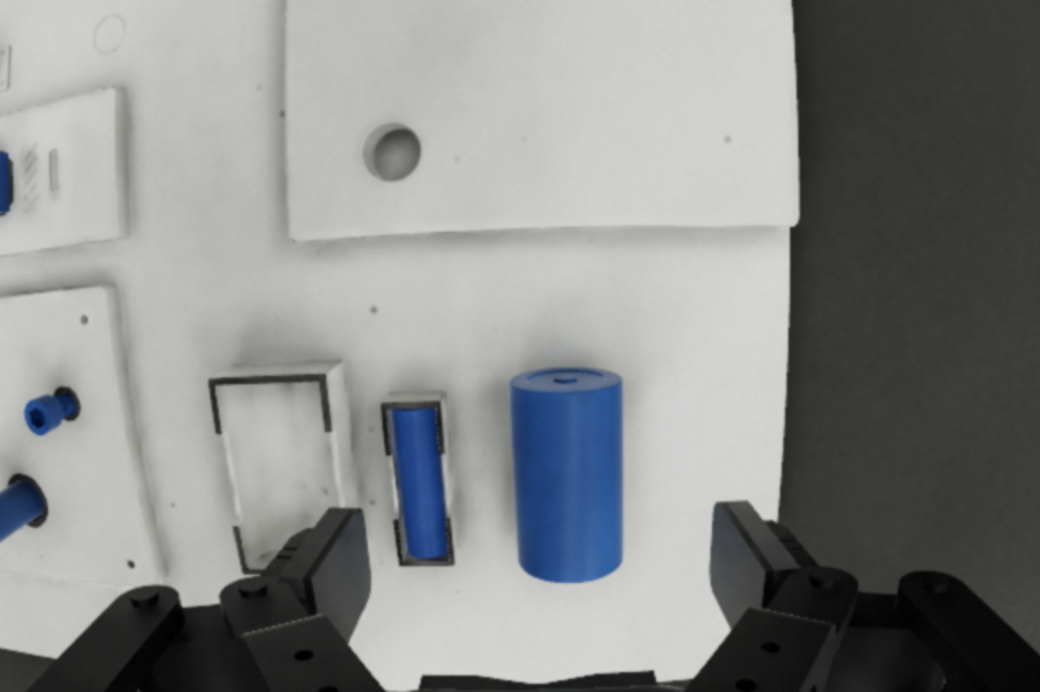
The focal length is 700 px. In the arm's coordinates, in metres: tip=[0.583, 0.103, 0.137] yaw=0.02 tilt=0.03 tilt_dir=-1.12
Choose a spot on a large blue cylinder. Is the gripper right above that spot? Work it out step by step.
Large blue cylinder: pixel (563, 469)
Going straight down, the gripper lands at: (536, 477)
Offset right in the image: about 0.008 m
Offset up in the image: about 0.003 m
Image right, in the arm's axes = (cos(yaw), sin(yaw)) = (cos(0.02), sin(0.02)) = (1.000, 0.020)
Image up, in the arm's axes = (-sin(yaw), cos(yaw)) = (-0.020, 1.000)
Move = offset right * image right + offset up * image up = 0.008 * (1.000, 0.020) + 0.003 * (-0.020, 1.000) = (0.008, 0.003) m
Goal = tip + move = (0.583, 0.103) + (0.008, 0.003) = (0.591, 0.106) m
Distance to move = sqrt(0.008^2 + 0.003^2) = 0.009 m
Lined up (within 0.02 m)? 0.009 < 0.02, so yes
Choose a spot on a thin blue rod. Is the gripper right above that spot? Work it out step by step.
Thin blue rod: pixel (418, 494)
Going straight down, the gripper lands at: (536, 477)
Offset right in the image: about -0.036 m
Offset up in the image: about -0.011 m
Image right, in the arm's axes = (cos(yaw), sin(yaw)) = (cos(0.02), sin(0.02)) = (1.000, 0.020)
Image up, in the arm's axes = (-sin(yaw), cos(yaw)) = (-0.020, 1.000)
Move = offset right * image right + offset up * image up = -0.036 * (1.000, 0.020) + (-0.011) * (-0.020, 1.000) = (-0.036, -0.012) m
Goal = tip + move = (0.583, 0.103) + (-0.036, -0.012) = (0.547, 0.091) m
Distance to move = sqrt((-0.036)^2 + (-0.012)^2) = 0.038 m
Lined up (within 0.02 m)? 0.038 >= 0.02, so no
